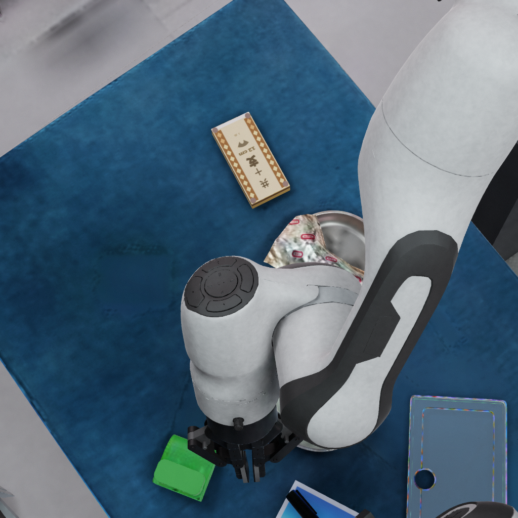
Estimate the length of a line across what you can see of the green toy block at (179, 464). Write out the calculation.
Physical span ≈ 6.4 cm
Edges: (161, 457), (210, 477)
Span in pixels = √((210 - 161)² + (477 - 457)²) = 53 px
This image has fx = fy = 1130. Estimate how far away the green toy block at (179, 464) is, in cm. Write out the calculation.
Depth = focal length × physical span / span in pixels = 1130 × 6.4 / 53 = 136.5 cm
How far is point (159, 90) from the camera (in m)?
1.544
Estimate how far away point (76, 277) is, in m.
1.476
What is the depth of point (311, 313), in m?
1.043
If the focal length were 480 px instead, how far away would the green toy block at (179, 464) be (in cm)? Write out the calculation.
Depth = focal length × physical span / span in pixels = 480 × 6.4 / 53 = 58.0 cm
